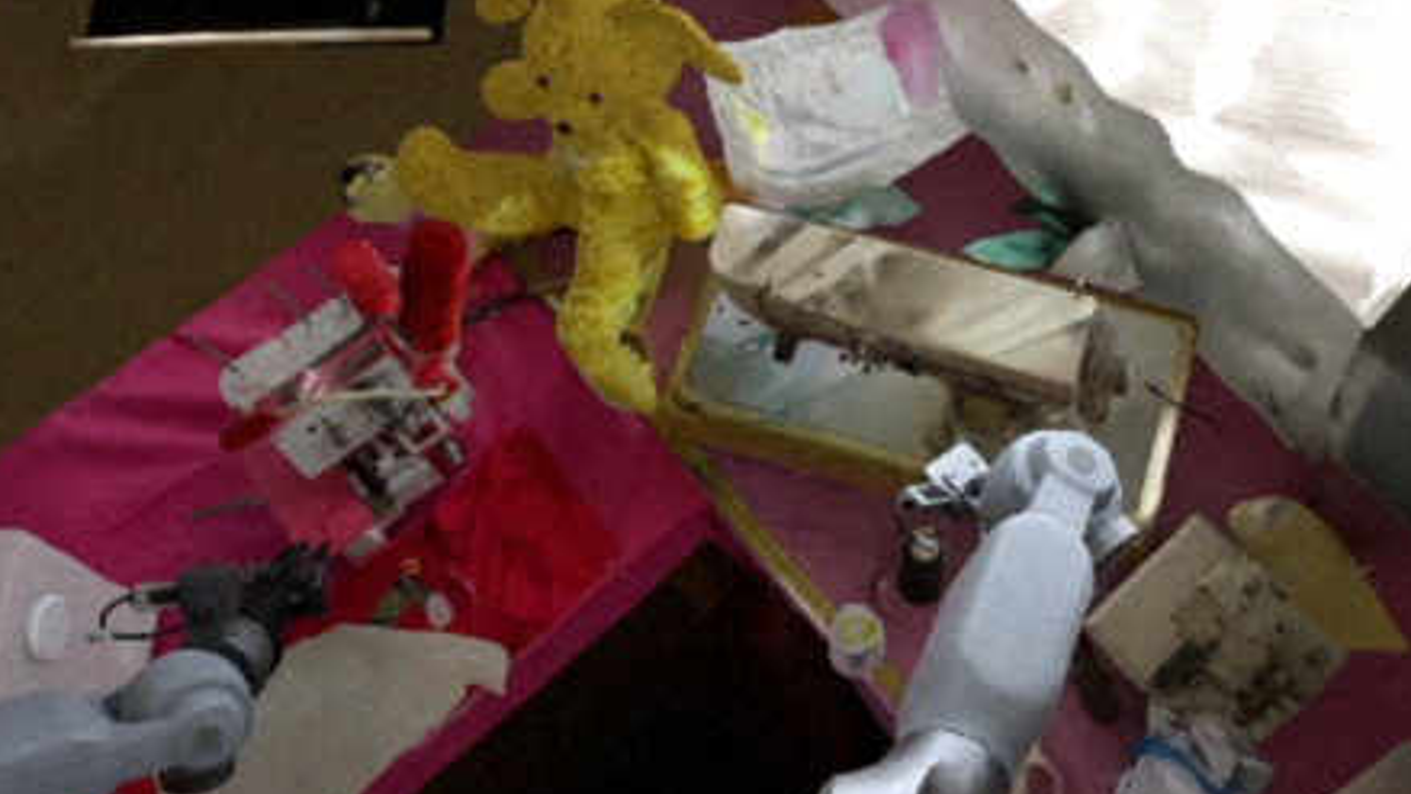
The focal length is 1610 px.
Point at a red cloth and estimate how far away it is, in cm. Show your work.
Position in the image: (483, 583)
Opposite edges: (408, 535), (517, 655)
Apparent size = √((517 − 408)² + (655 − 535)²) = 162 px
Physical size ≈ 17.1 cm
Depth = focal length × physical size ÷ apparent size = 1610 × 17.1 ÷ 162 = 169.9 cm
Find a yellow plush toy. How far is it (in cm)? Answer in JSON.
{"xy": [589, 91], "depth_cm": 149.1}
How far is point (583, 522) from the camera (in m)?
1.640
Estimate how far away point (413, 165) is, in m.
1.678
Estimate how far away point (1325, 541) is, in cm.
146.3
